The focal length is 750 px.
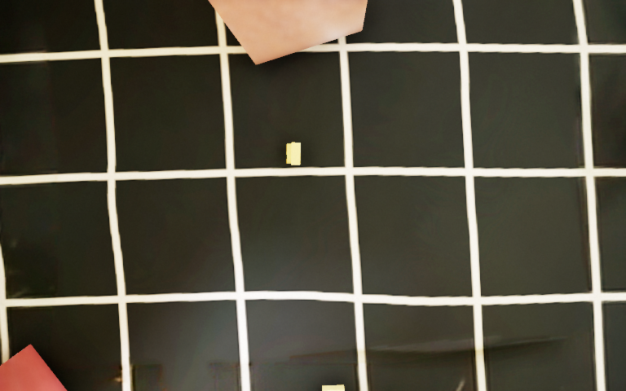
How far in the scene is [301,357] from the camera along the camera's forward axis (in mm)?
265

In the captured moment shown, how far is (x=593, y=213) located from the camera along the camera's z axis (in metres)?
0.26

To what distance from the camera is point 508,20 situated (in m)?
0.26

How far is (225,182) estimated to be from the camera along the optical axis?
0.26 meters

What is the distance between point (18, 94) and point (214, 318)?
105 mm

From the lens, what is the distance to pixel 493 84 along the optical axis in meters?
0.26

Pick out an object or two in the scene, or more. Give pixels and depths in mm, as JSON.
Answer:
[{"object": "loose yellow brick", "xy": [293, 154], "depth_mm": 260}]

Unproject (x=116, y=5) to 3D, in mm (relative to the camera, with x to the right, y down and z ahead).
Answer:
(-70, -67, 264)

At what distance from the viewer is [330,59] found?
0.26 m

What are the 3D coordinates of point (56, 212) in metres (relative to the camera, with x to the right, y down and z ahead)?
(-0.091, 0.006, 0.265)

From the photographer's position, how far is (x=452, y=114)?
264mm

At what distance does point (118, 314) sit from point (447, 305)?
11.6cm

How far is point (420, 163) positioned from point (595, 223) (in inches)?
2.58

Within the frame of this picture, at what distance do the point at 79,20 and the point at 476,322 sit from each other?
0.18m

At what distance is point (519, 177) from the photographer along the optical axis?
264 mm
